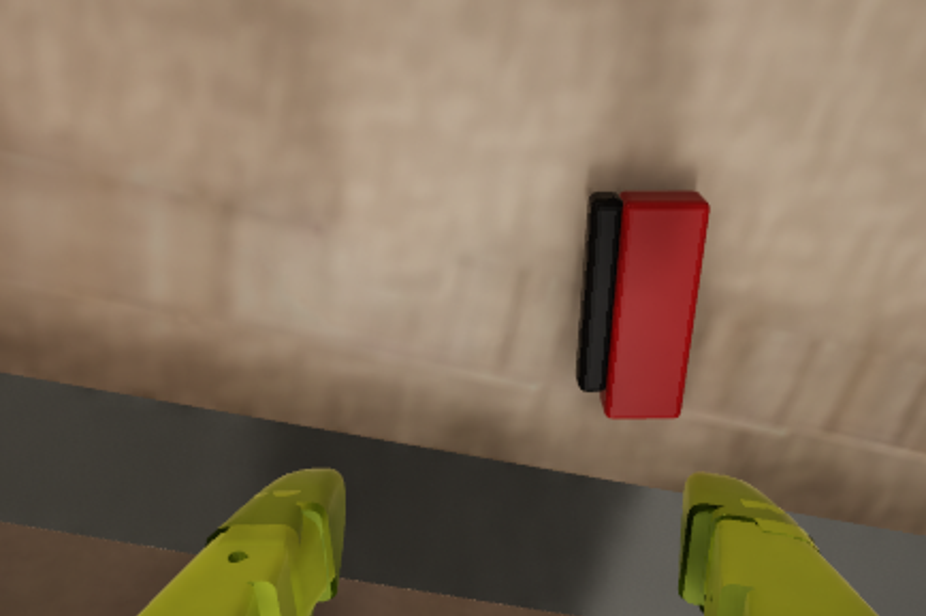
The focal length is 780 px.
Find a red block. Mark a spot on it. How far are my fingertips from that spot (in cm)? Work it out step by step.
Where the fingertips would meet: pixel (467, 490), depth ≈ 8.3 cm
Red block: pixel (636, 316), depth ≈ 10.6 cm
Forward = object depth - fingertip depth = 10.6 - 8.3 = 2.3 cm
Right of the fingertips ≈ 2.3 cm
Down from the fingertips ≈ -1.7 cm
Total distance = sqrt(forward^2 + right^2 + down^2) = sqrt(2.3^2 + 2.3^2 + (-1.7)^2) = 3.7 cm
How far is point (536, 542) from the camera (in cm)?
104.1
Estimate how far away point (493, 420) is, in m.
0.122
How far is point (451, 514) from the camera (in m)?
1.020
